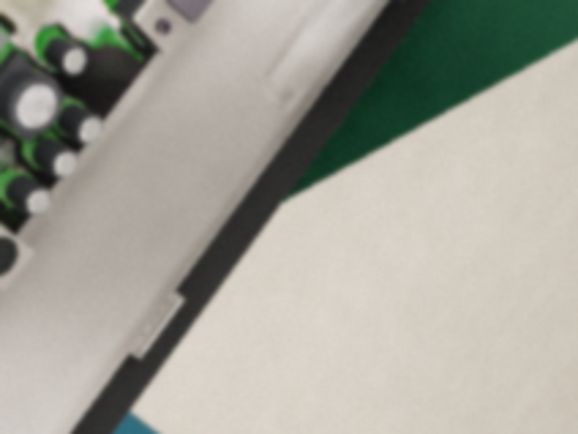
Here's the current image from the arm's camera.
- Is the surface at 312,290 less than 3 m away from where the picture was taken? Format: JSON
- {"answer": true}
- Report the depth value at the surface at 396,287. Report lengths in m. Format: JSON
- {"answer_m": 1.73}
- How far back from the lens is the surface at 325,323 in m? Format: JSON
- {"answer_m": 1.65}
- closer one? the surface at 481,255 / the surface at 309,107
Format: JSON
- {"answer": "surface at 309,107"}
